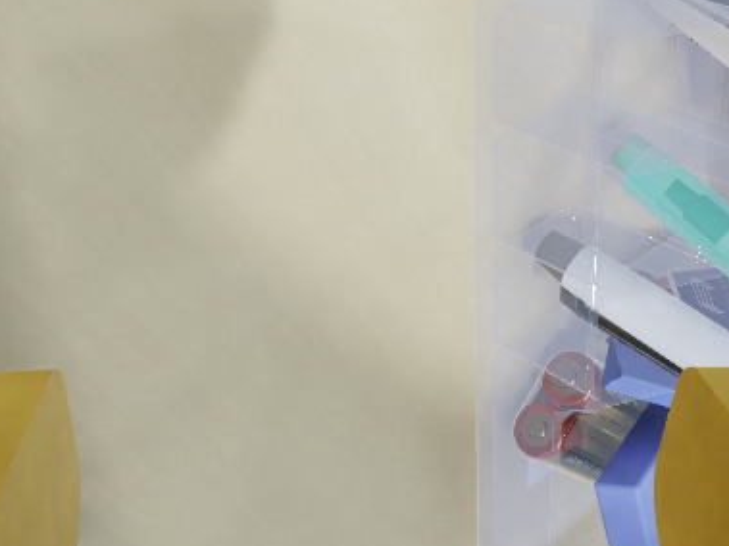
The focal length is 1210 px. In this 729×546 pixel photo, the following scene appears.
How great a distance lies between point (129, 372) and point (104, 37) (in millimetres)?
61

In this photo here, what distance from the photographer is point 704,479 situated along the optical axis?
8.3 centimetres

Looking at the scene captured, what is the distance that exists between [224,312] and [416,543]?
0.104 metres

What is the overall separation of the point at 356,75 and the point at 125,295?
0.058m

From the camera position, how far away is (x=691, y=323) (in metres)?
0.255

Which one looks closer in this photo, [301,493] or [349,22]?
[349,22]

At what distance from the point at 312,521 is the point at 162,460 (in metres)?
0.051

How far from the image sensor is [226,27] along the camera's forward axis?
0.195 meters

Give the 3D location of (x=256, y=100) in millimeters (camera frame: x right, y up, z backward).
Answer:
(-18, 29, -205)

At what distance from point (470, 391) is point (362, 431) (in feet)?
0.114

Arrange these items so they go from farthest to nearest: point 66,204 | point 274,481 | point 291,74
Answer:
1. point 274,481
2. point 291,74
3. point 66,204

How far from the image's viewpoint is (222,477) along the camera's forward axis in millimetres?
237

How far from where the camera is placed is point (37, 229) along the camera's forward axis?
0.606 ft

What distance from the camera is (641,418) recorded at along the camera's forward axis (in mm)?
308

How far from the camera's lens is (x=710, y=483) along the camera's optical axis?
3.21 inches

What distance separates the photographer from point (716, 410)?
0.263ft

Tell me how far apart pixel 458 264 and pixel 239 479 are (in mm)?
67

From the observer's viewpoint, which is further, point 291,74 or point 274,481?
point 274,481

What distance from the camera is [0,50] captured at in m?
0.169

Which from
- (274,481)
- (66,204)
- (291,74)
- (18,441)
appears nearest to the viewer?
(18,441)

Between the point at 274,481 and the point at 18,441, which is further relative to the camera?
the point at 274,481

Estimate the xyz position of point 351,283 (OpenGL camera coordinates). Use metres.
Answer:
(-0.003, -0.002, -0.241)

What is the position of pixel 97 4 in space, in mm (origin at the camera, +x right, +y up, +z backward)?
(-40, 40, -177)
